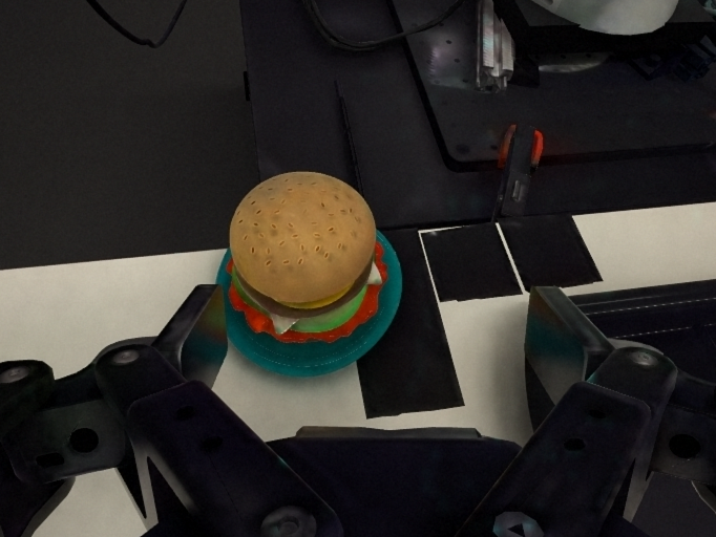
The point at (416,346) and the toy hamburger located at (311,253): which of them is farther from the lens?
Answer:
the point at (416,346)
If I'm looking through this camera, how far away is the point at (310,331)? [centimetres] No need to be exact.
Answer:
around 24 centimetres
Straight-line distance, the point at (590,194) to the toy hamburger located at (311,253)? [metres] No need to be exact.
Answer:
around 0.28 metres
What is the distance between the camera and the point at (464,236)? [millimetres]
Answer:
around 312 millimetres
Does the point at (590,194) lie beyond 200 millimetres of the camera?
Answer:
yep
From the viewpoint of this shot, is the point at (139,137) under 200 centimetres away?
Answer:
yep
